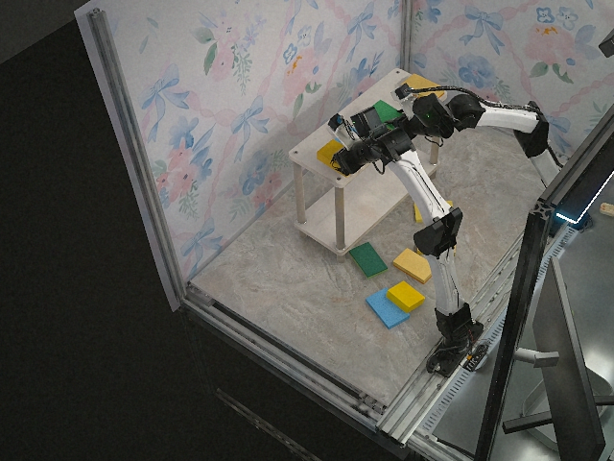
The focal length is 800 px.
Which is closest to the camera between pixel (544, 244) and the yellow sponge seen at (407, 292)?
Pixel (544, 244) is closer.
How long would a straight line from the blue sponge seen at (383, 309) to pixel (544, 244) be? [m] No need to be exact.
approx 1.0 m
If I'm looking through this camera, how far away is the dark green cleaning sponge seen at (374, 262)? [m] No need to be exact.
Looks like 2.4 m.
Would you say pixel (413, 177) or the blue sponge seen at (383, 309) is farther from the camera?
The blue sponge seen at (383, 309), by depth.
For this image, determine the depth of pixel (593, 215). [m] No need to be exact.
Around 2.5 m.
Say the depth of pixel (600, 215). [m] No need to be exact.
Approximately 2.5 m.
